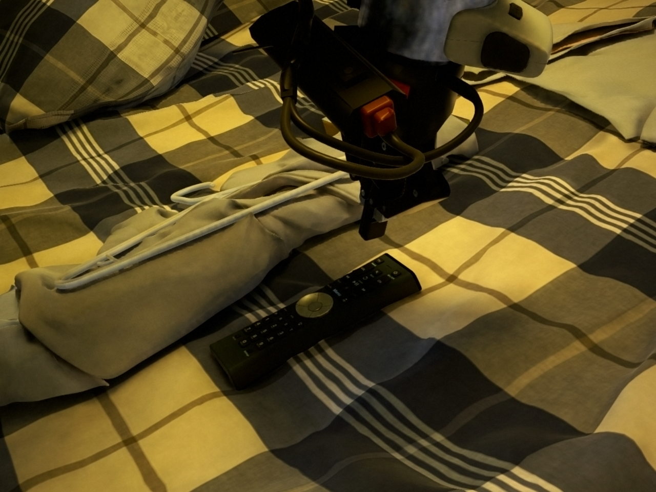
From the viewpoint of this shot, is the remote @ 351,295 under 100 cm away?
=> yep
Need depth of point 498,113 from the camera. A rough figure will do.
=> 90 cm
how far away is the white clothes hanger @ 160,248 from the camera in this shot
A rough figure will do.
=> 62 cm
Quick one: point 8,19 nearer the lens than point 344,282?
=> nope
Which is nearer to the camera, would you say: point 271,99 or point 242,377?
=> point 242,377
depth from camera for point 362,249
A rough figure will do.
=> 70 cm
